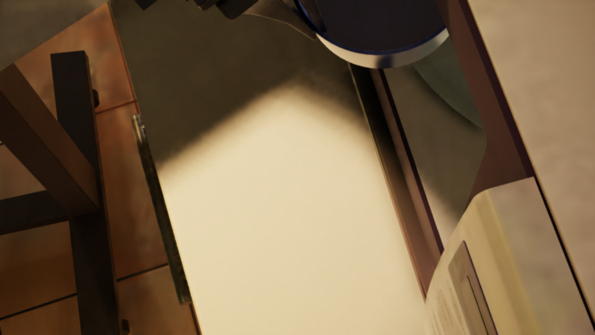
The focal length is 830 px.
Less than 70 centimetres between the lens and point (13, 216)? No
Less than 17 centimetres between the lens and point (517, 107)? No
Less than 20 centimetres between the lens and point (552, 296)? No
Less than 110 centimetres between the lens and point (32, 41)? Yes
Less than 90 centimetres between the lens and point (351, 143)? Yes
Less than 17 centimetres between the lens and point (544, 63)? No
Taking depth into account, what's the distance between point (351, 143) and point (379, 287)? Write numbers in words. Eleven centimetres
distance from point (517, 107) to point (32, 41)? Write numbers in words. Forty-six centimetres
